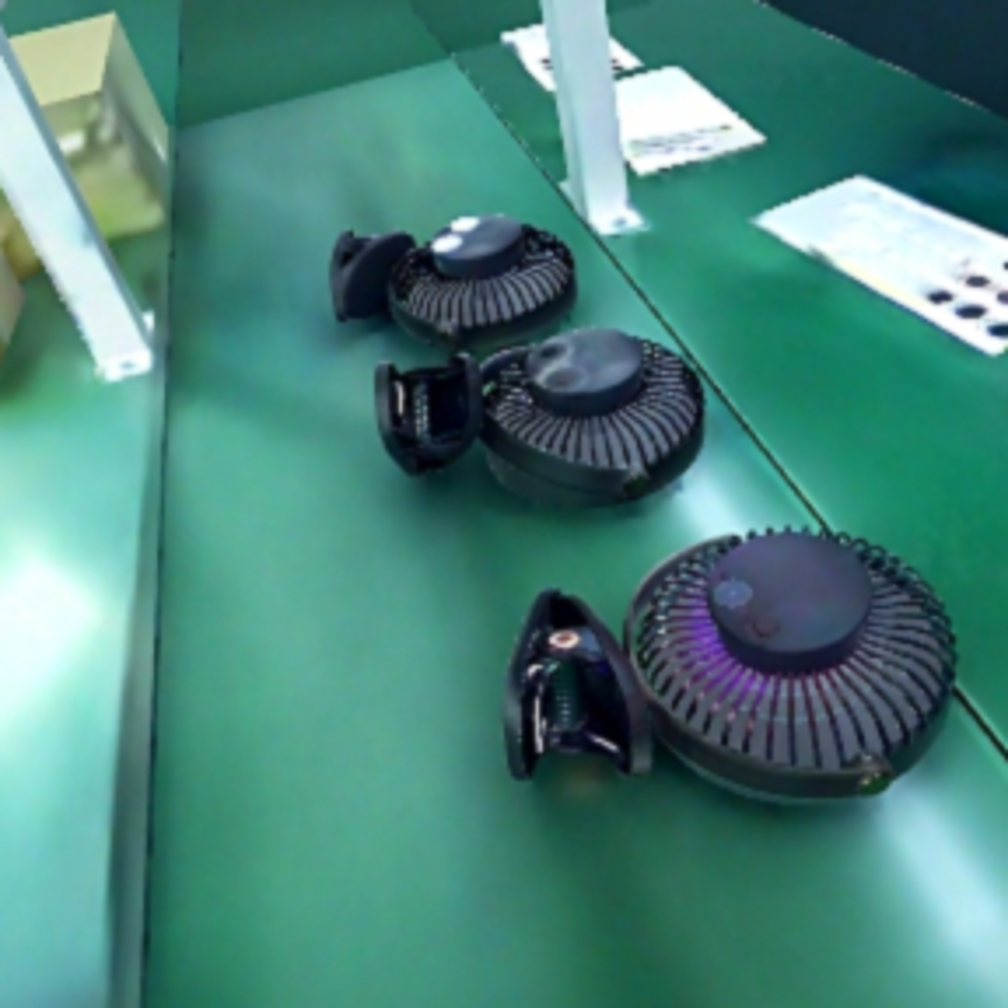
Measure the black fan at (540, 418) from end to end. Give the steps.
True span ≈ 20.1 cm
Endpoints: (378, 418), (703, 418)
Span in pixels = 703 - 378 = 325 px
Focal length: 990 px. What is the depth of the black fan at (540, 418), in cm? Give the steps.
Depth = focal length · true span / span in pixels = 990 · 20.1 / 325 = 61.2 cm
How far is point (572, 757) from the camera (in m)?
0.48
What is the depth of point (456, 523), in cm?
62.9
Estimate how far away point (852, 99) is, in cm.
103.0
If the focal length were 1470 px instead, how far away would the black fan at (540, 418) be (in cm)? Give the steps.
Depth = focal length · true span / span in pixels = 1470 · 20.1 / 325 = 90.9 cm
